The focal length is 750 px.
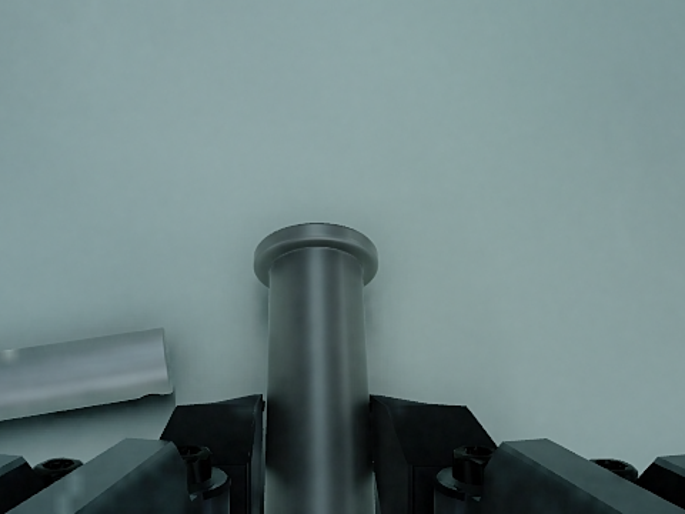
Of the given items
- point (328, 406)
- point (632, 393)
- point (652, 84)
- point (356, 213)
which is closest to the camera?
point (328, 406)

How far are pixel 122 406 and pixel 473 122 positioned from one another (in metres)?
0.12

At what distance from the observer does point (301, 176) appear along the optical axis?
0.19 metres

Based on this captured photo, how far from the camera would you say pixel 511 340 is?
16.6 cm

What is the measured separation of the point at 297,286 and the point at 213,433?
0.165 feet

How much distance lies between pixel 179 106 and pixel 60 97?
0.03m

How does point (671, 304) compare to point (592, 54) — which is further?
point (592, 54)

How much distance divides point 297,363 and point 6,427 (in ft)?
0.21

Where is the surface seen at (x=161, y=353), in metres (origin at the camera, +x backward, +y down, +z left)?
(-0.145, 0.019, 0.035)

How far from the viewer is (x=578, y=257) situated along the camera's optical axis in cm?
18.0

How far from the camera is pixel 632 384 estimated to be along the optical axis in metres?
0.16

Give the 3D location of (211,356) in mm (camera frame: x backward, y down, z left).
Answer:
(-160, 21, 28)

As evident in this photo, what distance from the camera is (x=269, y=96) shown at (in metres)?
0.21

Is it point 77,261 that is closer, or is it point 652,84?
point 77,261

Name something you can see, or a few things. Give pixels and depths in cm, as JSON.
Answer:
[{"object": "thick pin", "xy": [298, 407], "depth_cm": 13.2}, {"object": "thin pin", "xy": [54, 373], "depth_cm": 14.1}]

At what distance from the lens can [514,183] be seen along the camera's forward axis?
0.19 metres

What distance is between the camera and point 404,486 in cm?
9.2

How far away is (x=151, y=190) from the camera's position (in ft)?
0.61
